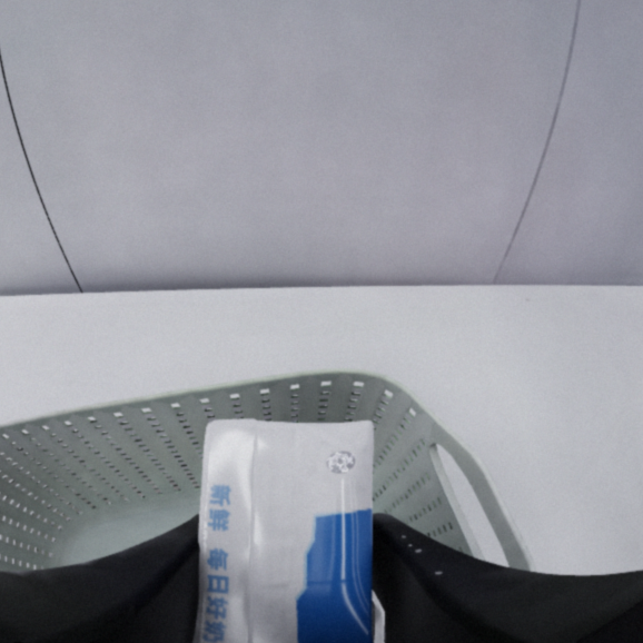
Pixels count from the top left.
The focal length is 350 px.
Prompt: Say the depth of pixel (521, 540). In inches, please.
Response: Close to 2.9 inches.

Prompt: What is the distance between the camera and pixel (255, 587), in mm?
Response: 51 millimeters.

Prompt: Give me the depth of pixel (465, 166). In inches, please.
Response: Roughly 8.6 inches from the viewpoint.

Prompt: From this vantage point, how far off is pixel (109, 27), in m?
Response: Pixel (109, 27) sits about 0.128 meters away.

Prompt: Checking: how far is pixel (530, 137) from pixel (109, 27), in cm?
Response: Around 29.1 centimeters, point to point.

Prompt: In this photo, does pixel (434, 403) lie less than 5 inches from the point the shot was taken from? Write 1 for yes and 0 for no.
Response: 0

